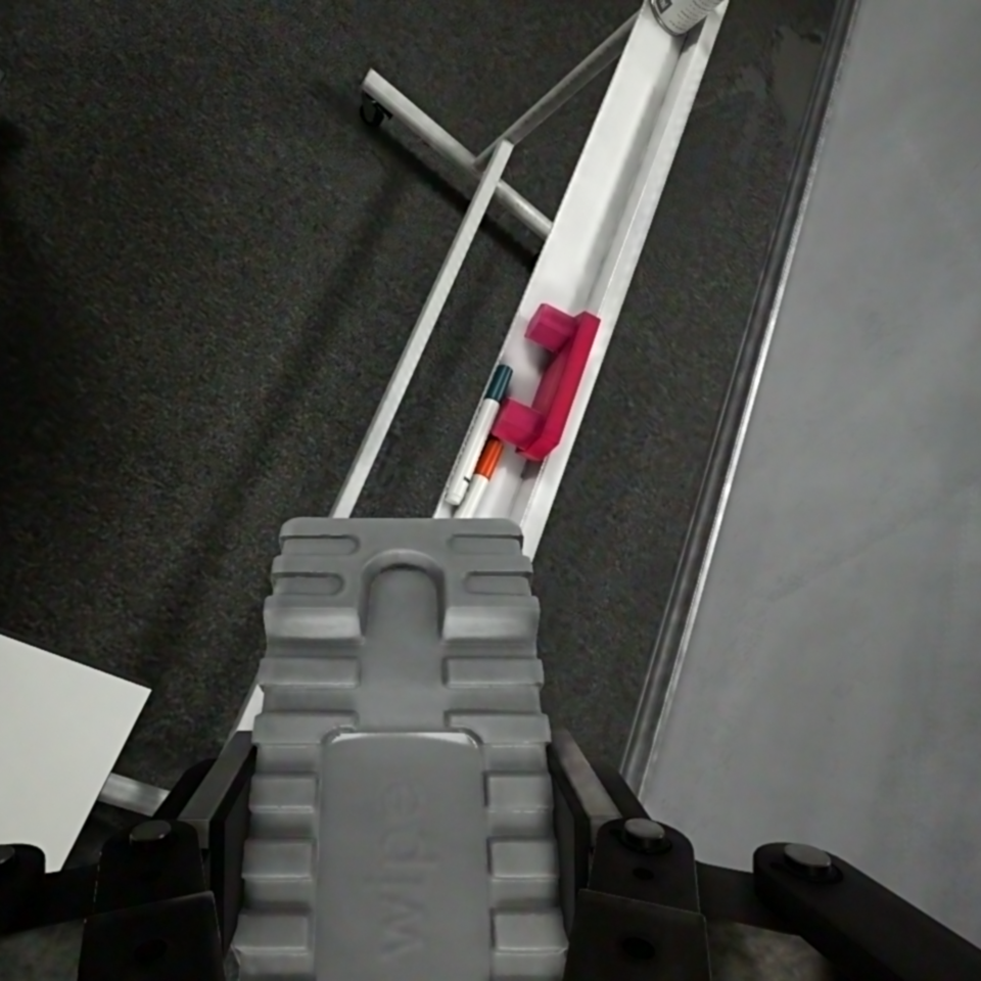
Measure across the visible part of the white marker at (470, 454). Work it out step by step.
Real size ≈ 10.2 cm
Edge pixels: (450, 503), (493, 399)
Size in pixels = √((493 − 450)² + (503 − 399)²) = 113 px
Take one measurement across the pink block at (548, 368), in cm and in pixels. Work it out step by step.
Real size ≈ 13.5 cm
Edge pixels: (518, 454), (568, 314)
Size in pixels = √((568 − 518)² + (454 − 314)²) = 149 px
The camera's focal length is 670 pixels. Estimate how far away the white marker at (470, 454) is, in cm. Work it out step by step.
Depth = focal length × real size ÷ size in pixels = 670 × 10.2 ÷ 113 = 60.5 cm
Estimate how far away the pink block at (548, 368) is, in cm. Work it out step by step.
Depth = focal length × real size ÷ size in pixels = 670 × 13.5 ÷ 149 = 60.7 cm
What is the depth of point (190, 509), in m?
1.11
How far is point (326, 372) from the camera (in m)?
1.25
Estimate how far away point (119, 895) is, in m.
0.08
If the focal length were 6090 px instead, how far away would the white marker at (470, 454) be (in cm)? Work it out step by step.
Depth = focal length × real size ÷ size in pixels = 6090 × 10.2 ÷ 113 = 549.7 cm
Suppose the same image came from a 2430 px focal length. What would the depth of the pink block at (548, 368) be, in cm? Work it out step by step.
Depth = focal length × real size ÷ size in pixels = 2430 × 13.5 ÷ 149 = 220.2 cm
